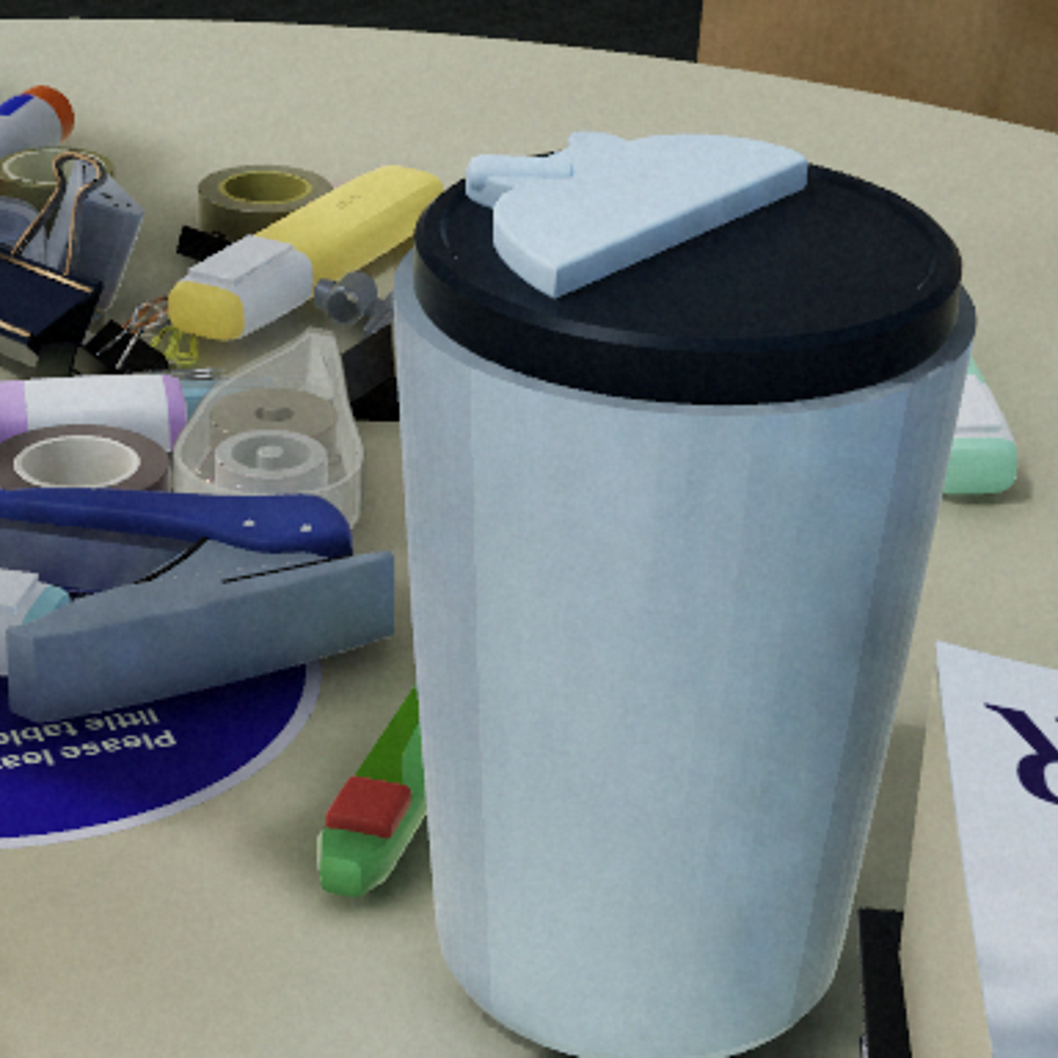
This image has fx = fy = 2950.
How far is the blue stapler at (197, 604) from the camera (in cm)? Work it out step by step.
Actual size ~ 6.9 cm
Opposite edges: (66, 604), (393, 604)
Apparent size = 393 - 66 = 327 px
Depth = focal length * actual size / apparent size = 2950 * 6.9 / 327 = 62.2 cm
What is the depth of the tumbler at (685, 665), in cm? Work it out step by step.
Actual size ~ 7.8 cm
Opposite edges: (413, 647), (903, 681)
Apparent size = sqrt((903 - 413)**2 + (681 - 647)**2) = 491 px
Depth = focal length * actual size / apparent size = 2950 * 7.8 / 491 = 46.9 cm
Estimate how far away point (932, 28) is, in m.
1.348
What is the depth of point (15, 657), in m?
0.578
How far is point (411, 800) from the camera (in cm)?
54.8
